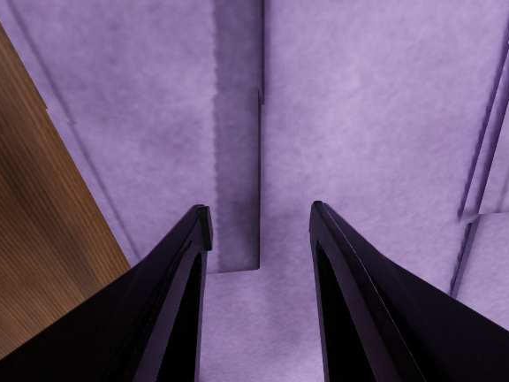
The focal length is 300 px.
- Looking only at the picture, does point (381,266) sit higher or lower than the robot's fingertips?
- Point (381,266) is lower in the picture.
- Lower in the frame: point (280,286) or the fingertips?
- Point (280,286) is lower in the frame.
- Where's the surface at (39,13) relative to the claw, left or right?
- With respect to the fingers, the surface at (39,13) is located on the left.
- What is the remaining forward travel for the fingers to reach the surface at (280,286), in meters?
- The surface at (280,286) lies ahead of the gripper tips, along the gripper axis, by 0.015 m.
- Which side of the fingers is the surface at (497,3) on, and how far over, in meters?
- The lateral shift required before the jaws line up with the surface at (497,3) is 0.072 m to the right.
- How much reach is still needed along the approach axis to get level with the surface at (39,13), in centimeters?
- Measured along the approach axis, the fingertips are short of the surface at (39,13) by 2.2 cm.
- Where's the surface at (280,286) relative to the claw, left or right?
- For alignment with the surface at (280,286), the direction of travel is right.
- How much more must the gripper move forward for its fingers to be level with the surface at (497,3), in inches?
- The fingertips would draw level with the surface at (497,3) after a forward move of 1.4 in.
